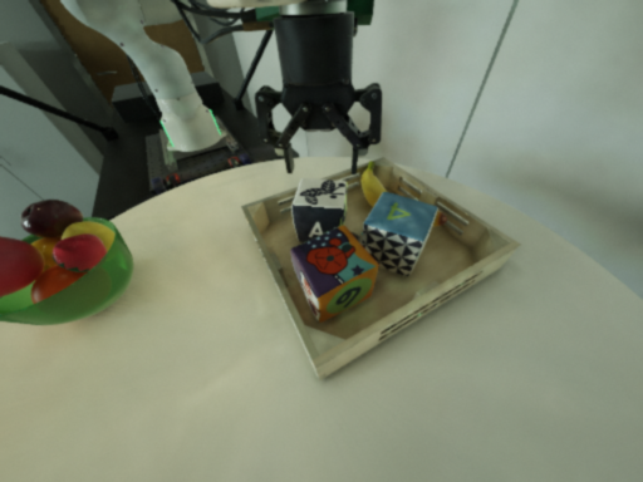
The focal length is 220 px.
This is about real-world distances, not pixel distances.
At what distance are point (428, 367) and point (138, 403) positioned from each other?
0.322 metres

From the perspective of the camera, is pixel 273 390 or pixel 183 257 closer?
pixel 273 390

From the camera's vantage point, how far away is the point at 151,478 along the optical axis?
0.205 m

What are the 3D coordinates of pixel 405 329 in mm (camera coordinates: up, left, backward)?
(-111, -105, -282)

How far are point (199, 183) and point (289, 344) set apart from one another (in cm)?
45.0

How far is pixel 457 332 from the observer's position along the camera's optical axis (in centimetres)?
27.6

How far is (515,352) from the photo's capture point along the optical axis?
25.8cm

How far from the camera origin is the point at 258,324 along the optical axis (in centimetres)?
29.7

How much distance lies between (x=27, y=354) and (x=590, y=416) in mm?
642

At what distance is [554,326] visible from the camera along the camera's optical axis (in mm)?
274

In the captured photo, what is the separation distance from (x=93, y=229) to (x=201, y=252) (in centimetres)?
13.6

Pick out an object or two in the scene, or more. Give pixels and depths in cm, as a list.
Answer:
- dark purple plum toy [43,212]: 28.1 cm
- yellow banana toy [374,193]: 40.6 cm
- patterned toy cube [383,227]: 28.6 cm

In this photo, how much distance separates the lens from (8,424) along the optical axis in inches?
9.42

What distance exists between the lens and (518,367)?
0.248m

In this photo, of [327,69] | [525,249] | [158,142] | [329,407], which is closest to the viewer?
[327,69]

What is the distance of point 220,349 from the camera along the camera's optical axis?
278mm

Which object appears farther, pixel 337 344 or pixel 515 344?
pixel 515 344

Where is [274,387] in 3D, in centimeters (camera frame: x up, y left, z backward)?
(-16.2, 5.2, -24.8)
